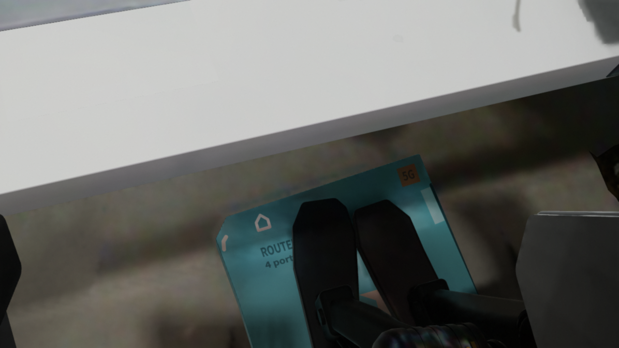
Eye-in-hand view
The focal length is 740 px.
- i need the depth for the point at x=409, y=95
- Its depth is about 34.5 cm.
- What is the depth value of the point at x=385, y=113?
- Roughly 34.8 cm from the viewpoint.
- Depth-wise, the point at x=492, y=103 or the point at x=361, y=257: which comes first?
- I'd say the point at x=492, y=103.
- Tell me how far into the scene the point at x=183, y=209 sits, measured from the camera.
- Somewhere near 110.2 cm.
